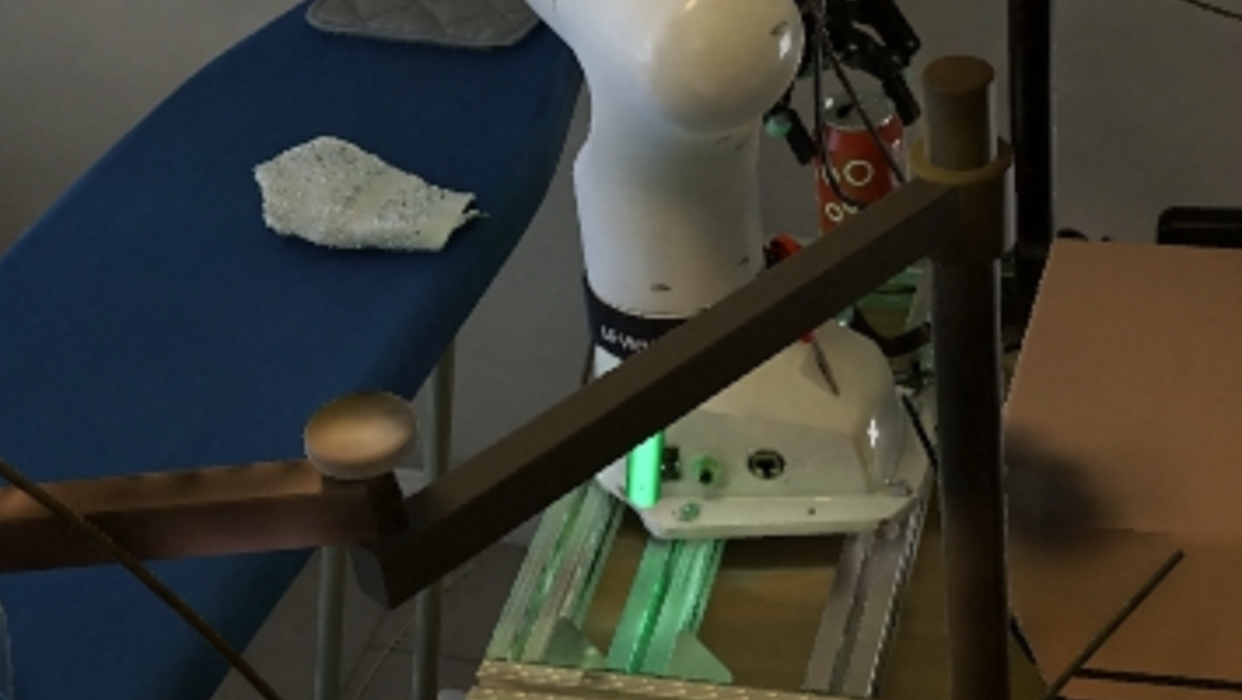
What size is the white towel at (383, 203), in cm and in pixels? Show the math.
Physical span ≈ 15.8 cm
Edge pixels: (251, 172), (464, 222)
Span in pixels = √((464 - 251)² + (222 - 172)²) = 219 px
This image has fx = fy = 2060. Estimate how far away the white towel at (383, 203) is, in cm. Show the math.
Depth = focal length · physical span / span in pixels = 2060 · 15.8 / 219 = 148.6 cm
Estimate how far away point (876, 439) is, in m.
1.272
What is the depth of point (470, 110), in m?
1.653
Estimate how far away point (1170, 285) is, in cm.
120.1
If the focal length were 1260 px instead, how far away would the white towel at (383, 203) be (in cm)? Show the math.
Depth = focal length · physical span / span in pixels = 1260 · 15.8 / 219 = 90.9 cm
